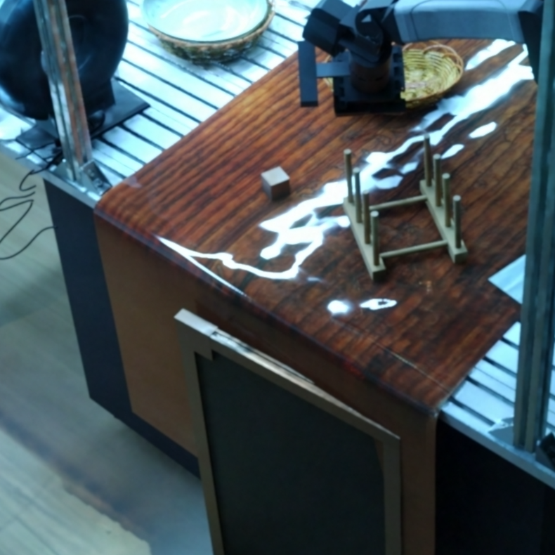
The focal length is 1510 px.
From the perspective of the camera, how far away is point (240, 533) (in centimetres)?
237.5

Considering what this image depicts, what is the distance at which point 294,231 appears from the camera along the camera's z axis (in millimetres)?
2075

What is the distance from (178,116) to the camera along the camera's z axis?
2.275m

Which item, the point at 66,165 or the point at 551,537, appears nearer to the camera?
the point at 551,537

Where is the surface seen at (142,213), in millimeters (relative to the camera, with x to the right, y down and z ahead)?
(-190, -89, 2116)

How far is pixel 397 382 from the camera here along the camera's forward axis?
186.6 centimetres

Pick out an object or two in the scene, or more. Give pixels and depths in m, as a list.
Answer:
- wooden dish rack (434, 195): 2.083 m
- yellow wicker basket (431, 79): 2.283 m
- pale green dish (197, 15): 2.426 m

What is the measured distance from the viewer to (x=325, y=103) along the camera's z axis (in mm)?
2275

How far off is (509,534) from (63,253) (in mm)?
898

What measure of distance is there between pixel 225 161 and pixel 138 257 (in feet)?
0.644

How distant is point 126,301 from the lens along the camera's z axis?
2.238m

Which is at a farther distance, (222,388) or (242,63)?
(242,63)

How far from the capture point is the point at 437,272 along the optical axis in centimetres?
200.0

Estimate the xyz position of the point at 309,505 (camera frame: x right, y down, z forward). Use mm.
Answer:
(46, 328, 2176)

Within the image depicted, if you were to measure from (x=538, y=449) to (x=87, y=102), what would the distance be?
896 millimetres

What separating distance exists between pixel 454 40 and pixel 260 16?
12.15 inches

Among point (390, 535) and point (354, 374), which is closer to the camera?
point (354, 374)

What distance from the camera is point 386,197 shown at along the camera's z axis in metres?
2.112
